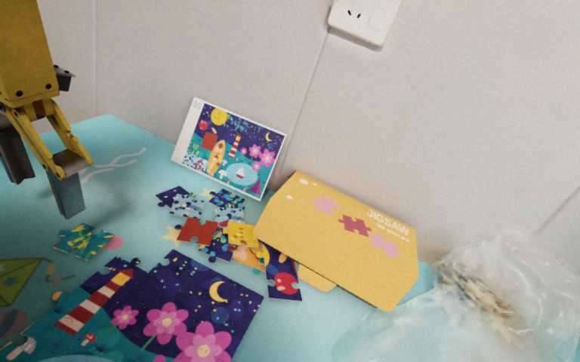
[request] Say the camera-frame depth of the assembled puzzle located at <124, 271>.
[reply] 0.366 m
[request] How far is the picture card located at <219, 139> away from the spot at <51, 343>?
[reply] 0.358 m
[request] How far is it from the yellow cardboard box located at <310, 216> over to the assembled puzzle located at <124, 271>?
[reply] 0.245 m
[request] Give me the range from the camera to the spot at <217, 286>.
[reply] 0.386 m
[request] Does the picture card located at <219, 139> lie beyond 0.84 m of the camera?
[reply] no
